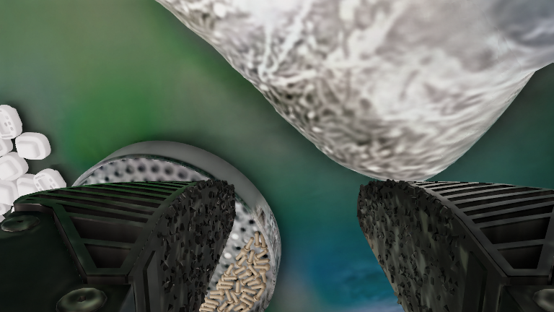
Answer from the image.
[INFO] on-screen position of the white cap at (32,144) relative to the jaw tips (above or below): Above
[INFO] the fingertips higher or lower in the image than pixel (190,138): Lower
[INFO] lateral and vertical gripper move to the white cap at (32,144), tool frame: Left: 12.6 cm and down: 2.7 cm
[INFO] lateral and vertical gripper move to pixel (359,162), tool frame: Right: 2.7 cm and down: 1.7 cm
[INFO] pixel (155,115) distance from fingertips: 13.3 cm
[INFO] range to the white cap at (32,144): 25.8 cm
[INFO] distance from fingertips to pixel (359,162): 7.6 cm
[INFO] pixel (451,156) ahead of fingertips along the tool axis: 6.9 cm
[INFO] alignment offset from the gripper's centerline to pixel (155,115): Left: 6.2 cm and down: 1.0 cm
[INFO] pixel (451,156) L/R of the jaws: Right
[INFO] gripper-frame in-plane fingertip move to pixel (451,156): Right: 6.3 cm and down: 1.5 cm
